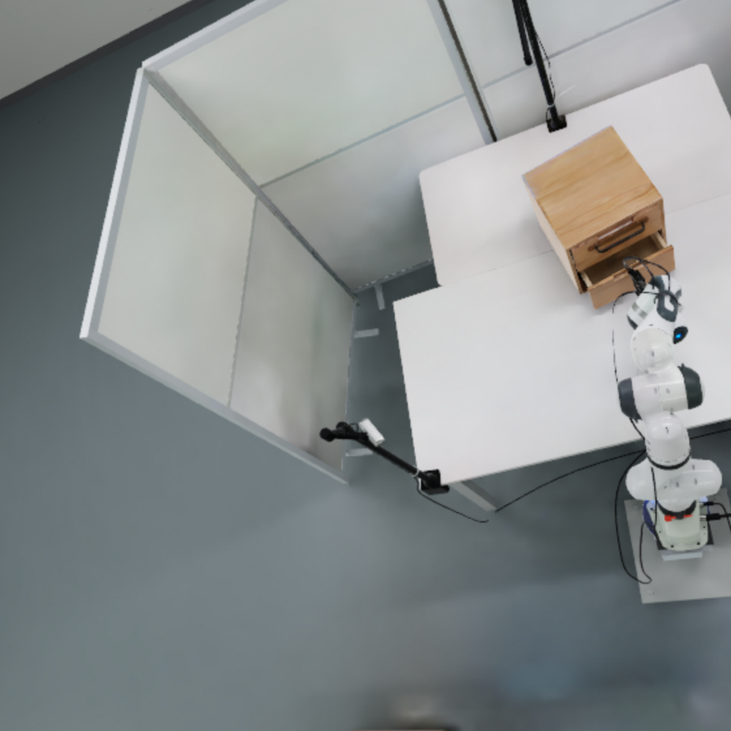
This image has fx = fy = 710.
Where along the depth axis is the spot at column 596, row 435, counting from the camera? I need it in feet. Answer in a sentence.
The spot at column 596, row 435 lies at roughly 7.8 ft from the camera.
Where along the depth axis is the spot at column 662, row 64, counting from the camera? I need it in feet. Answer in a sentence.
The spot at column 662, row 64 lies at roughly 9.1 ft from the camera.
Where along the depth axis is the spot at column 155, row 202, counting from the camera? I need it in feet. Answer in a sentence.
The spot at column 155, row 202 lies at roughly 8.0 ft from the camera.
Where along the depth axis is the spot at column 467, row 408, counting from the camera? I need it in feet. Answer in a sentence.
The spot at column 467, row 408 lies at roughly 8.6 ft from the camera.
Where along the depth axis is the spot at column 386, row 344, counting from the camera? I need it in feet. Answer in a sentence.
The spot at column 386, row 344 lies at roughly 12.3 ft from the camera.
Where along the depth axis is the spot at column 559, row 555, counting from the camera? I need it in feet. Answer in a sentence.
The spot at column 559, row 555 lies at roughly 9.9 ft from the camera.
